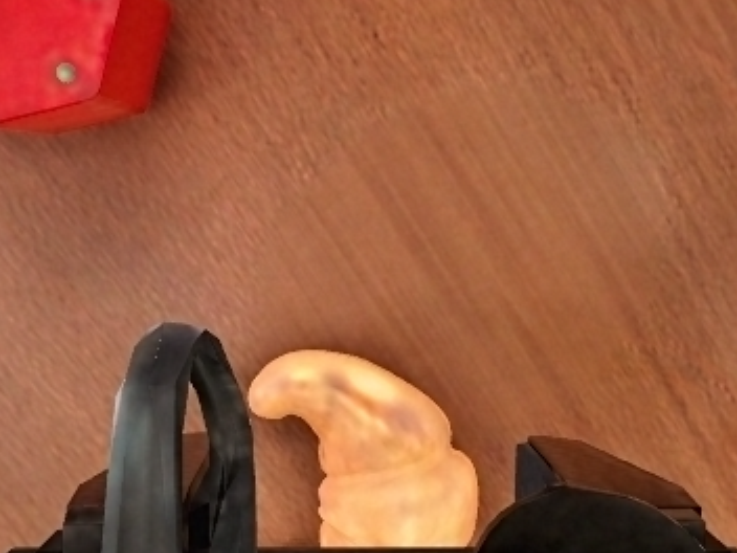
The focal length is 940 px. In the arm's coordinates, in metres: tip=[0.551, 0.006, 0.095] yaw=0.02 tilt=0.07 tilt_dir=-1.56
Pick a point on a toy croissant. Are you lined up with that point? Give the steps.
Toy croissant: at (423, 484)
Where the gripper would land: (369, 457)
Error right in the image ≈ 0.011 m
Error up in the image ≈ -0.005 m
Image right, in the arm's axes = (cos(yaw), sin(yaw)) = (cos(0.02), sin(0.02)) = (1.000, 0.020)
Image up, in the arm's axes = (-sin(yaw), cos(yaw)) = (-0.020, 1.000)
Move = error right * image right + error up * image up = 0.011 * (1.000, 0.020) + (-0.005) * (-0.020, 1.000) = (0.011, -0.005) m
Goal = tip + move = (0.551, 0.006) + (0.011, -0.005) = (0.562, 0.001) m
Distance to move = sqrt(0.011^2 + (-0.005)^2) = 0.012 m
Lined up (within 0.02 m)? 0.012 < 0.02, so yes
